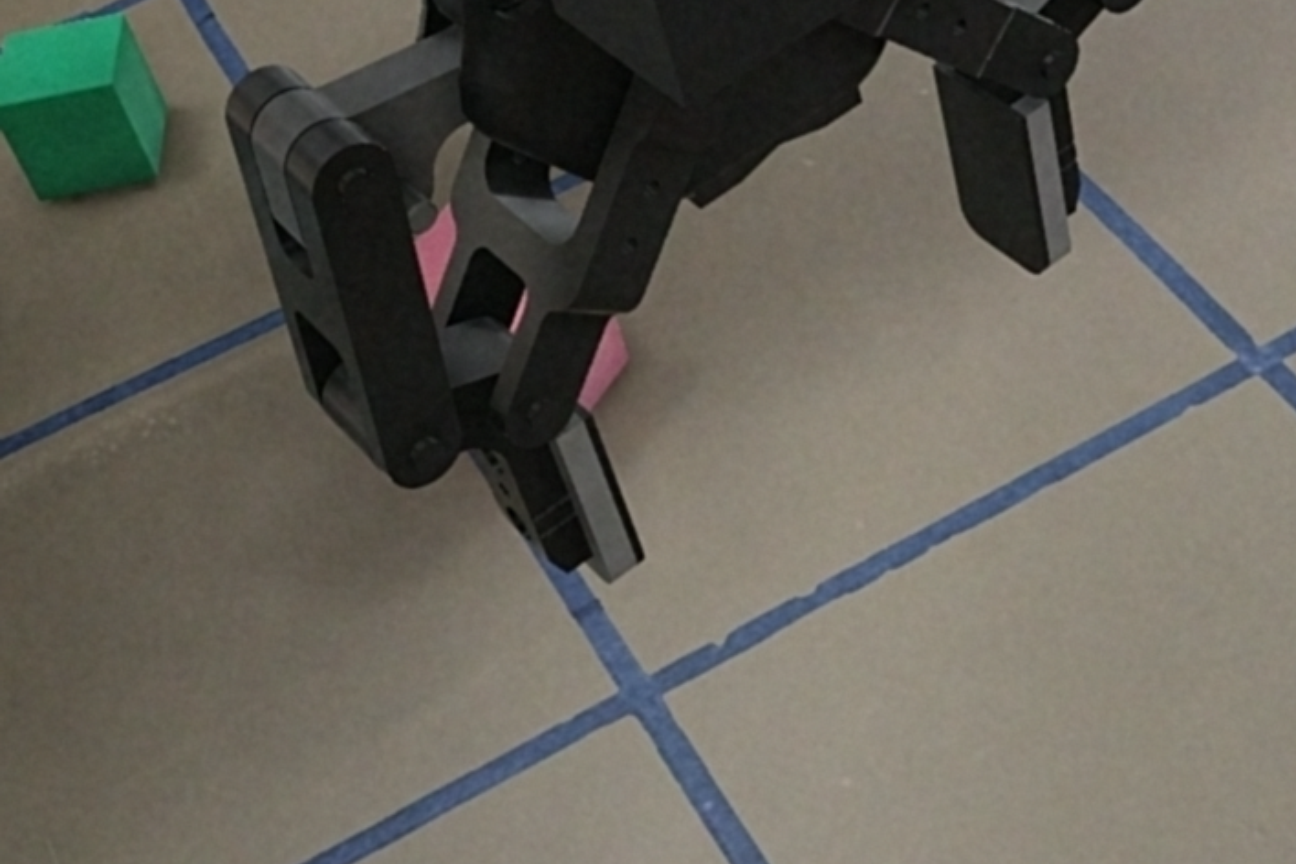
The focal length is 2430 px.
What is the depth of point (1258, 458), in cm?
80.2
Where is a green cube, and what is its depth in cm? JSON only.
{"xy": [81, 116], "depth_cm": 95.7}
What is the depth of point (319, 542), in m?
0.83
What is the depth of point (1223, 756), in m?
0.72
